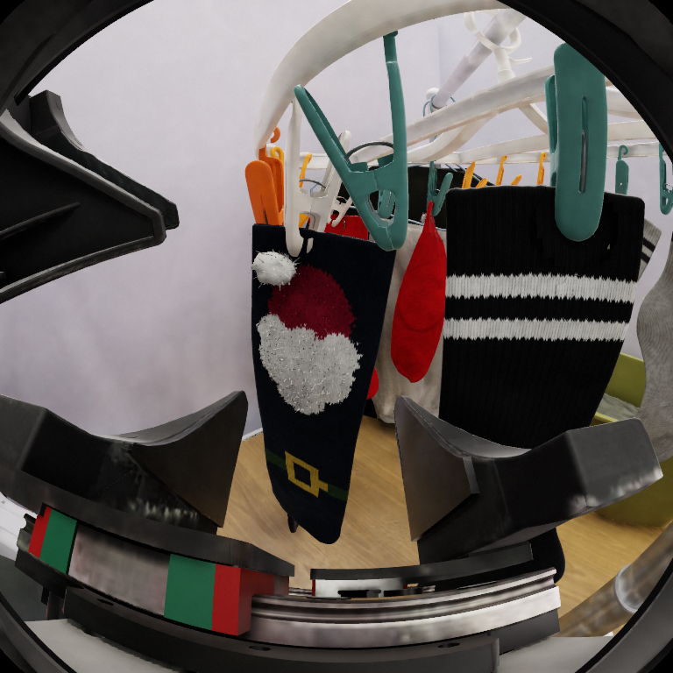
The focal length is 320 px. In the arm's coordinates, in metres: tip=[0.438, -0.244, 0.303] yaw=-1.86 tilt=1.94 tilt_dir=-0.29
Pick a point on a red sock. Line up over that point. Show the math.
Red sock: at (416, 348)
Spot straight below the gripper: (324, 600)
Offset right in the picture ~ 0.115 m
Offset up in the picture ~ 0.251 m
Picture right, in the arm's axes = (cos(yaw), sin(yaw)) = (cos(-1.86), sin(-1.86)) = (-0.285, -0.958)
Picture up, in the arm's axes = (-sin(yaw), cos(yaw)) = (0.958, -0.285)
Move = offset right * picture right + offset up * picture up = 0.115 * (-0.285, -0.958) + 0.251 * (0.958, -0.285) = (0.208, -0.182) m
Target = tip + move = (0.438, -0.244) + (0.208, -0.182) = (0.646, -0.426) m
Distance to move = sqrt(0.208**2 + (-0.182)**2) = 0.276 m
Lined up to begin with (within 0.02 m)? 0.276 >= 0.02, so no
